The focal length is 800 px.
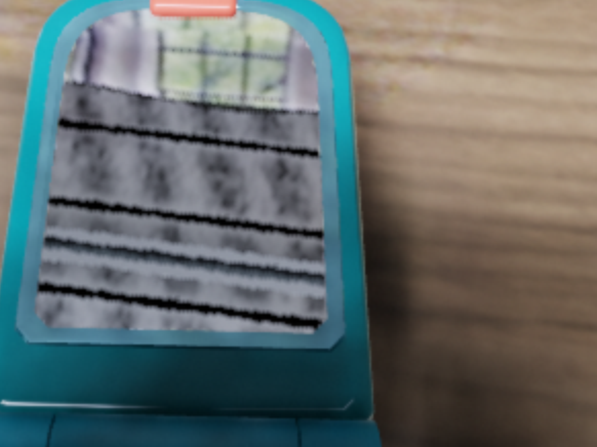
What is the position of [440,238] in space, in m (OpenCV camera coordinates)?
(0.023, 0.002, 0.140)

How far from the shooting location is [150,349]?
105 mm

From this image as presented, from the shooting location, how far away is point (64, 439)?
9.7cm

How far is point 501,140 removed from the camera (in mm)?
148

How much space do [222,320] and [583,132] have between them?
0.263ft

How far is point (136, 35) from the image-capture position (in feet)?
0.401

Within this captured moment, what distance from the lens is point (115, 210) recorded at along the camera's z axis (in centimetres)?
11.1

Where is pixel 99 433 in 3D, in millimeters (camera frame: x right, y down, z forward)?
(-25, 25, 98)

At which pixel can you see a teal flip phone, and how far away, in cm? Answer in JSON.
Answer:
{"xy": [234, 269], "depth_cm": 11.0}

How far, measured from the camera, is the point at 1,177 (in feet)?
0.445

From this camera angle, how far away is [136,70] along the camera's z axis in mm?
120

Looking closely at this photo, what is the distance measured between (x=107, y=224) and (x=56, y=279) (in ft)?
0.034

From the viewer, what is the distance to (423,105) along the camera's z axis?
0.149 m
